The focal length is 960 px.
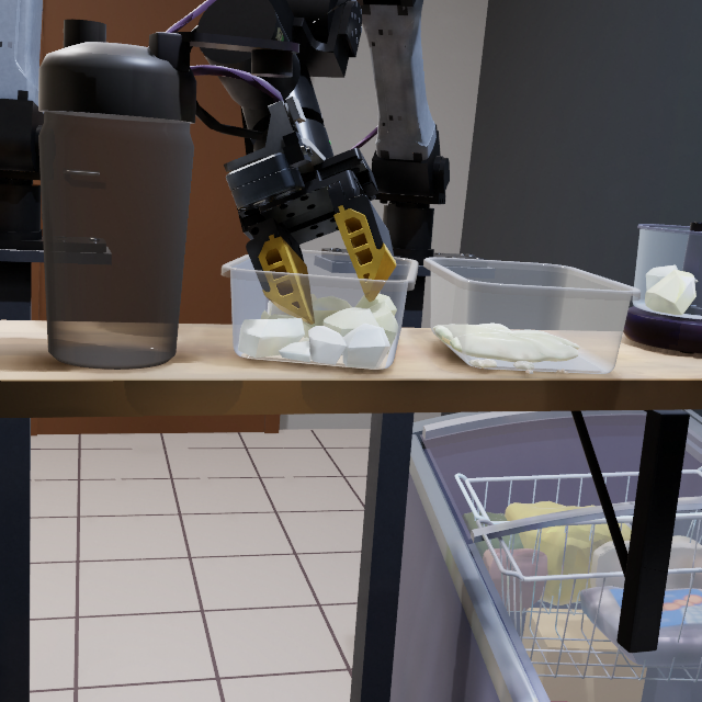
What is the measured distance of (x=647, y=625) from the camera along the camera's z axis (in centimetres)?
68.7

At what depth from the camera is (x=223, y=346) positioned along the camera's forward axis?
667 millimetres

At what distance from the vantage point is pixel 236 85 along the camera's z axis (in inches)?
26.05

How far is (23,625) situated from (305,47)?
764mm

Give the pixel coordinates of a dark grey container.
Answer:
(97, 292)

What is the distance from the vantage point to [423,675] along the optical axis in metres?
1.49

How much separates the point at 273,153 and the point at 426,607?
104.9cm

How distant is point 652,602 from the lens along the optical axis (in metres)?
0.68

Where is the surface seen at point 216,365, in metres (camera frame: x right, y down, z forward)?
(-0.084, 0.009, 0.603)

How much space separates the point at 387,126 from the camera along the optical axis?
108.0 cm

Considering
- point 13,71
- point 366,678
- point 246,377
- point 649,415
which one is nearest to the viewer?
point 246,377

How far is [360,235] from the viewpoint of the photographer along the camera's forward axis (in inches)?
26.14

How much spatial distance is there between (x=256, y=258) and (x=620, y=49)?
1957 millimetres

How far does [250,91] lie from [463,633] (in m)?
0.83

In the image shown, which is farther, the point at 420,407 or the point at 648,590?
the point at 648,590

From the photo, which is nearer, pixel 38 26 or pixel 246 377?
pixel 246 377

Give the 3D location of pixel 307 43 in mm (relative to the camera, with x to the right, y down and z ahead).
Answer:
(-32, -228, 712)

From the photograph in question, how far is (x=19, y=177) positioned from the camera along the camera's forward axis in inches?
40.15
